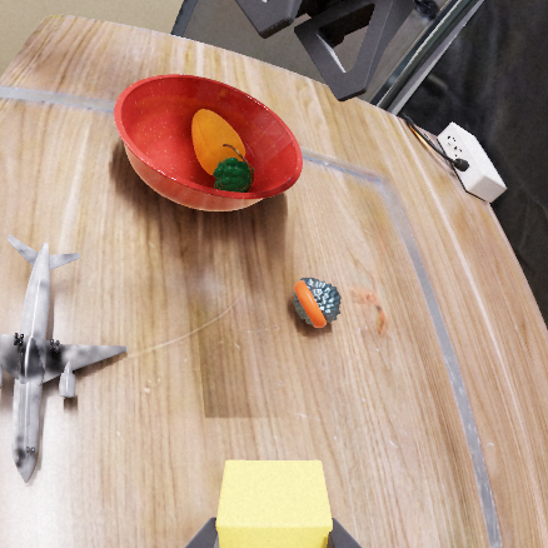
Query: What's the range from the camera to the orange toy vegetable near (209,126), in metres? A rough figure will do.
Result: Roughly 0.36m from the viewpoint.
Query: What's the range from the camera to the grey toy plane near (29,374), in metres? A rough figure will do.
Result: Roughly 0.20m from the viewpoint.
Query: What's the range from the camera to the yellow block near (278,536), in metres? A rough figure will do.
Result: Roughly 0.08m from the viewpoint.
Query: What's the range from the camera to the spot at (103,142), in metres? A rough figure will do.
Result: Roughly 0.35m from the viewpoint.
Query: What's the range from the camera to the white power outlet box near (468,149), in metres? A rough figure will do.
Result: Roughly 0.65m from the viewpoint.
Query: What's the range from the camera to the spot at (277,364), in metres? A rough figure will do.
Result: Roughly 0.30m from the viewpoint.
